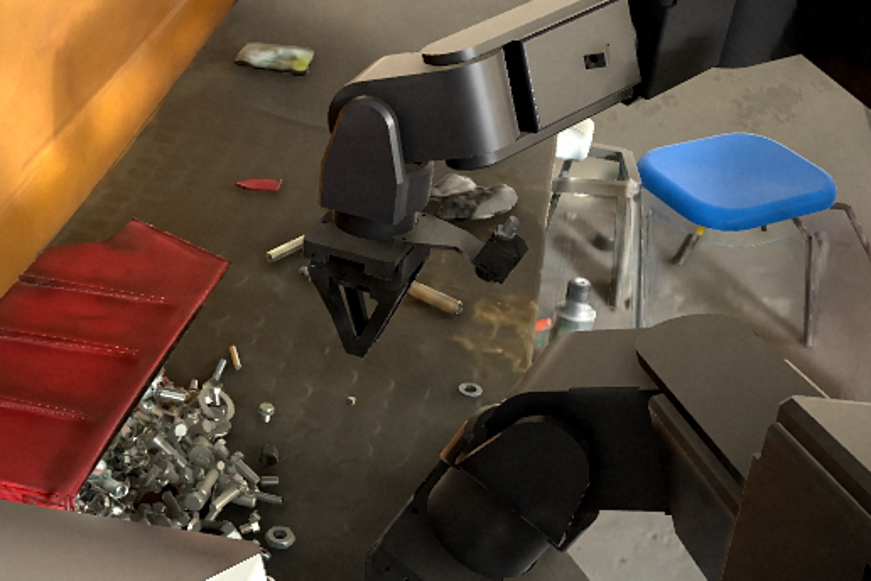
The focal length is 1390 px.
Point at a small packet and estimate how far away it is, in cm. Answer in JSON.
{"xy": [299, 65], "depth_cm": 158.0}
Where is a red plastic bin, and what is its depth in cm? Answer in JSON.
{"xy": [22, 377], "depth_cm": 79.7}
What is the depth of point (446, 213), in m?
1.277
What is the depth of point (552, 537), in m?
0.582
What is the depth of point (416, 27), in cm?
175.4
